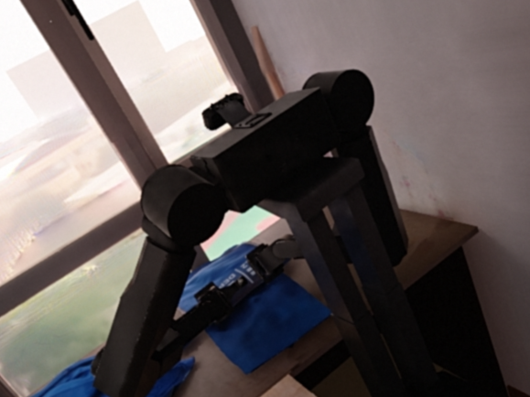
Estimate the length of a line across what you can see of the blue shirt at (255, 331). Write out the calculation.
True size ≈ 28.4 cm
Opposite edges: (226, 356), (306, 290)
Size in pixels = √((306 - 226)² + (356 - 290)²) = 104 px
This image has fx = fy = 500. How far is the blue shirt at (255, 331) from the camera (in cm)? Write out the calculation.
Distance = focal length · true size / size in pixels = 500 · 28.4 / 104 = 136.5 cm
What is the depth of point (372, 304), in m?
1.084
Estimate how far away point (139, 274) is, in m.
0.903
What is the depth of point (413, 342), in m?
1.084
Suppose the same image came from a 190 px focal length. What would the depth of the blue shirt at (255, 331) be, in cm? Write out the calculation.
Distance = focal length · true size / size in pixels = 190 · 28.4 / 104 = 51.9 cm
